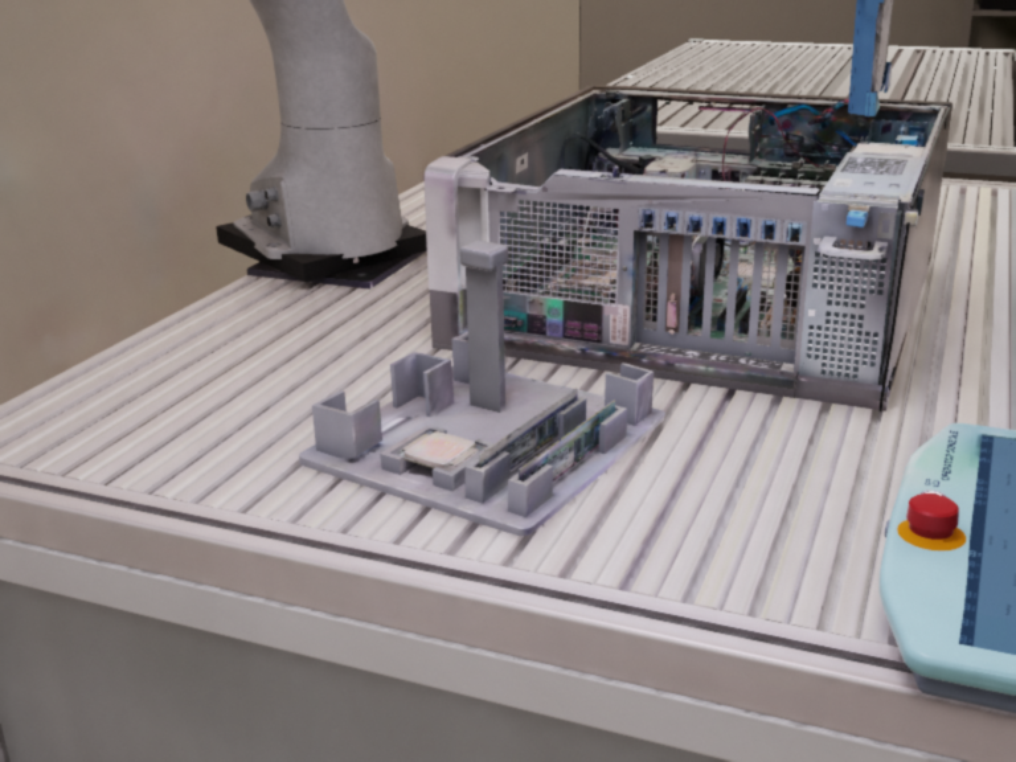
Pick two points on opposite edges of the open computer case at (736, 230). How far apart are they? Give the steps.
Real span: about 45.5 cm
Edge pixels: (424, 187), (931, 258)
Span in pixels = sqrt((931 - 424)^2 + (258 - 187)^2) = 512 px
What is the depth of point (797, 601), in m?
0.70
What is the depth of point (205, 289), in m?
2.27
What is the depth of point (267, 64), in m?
2.37
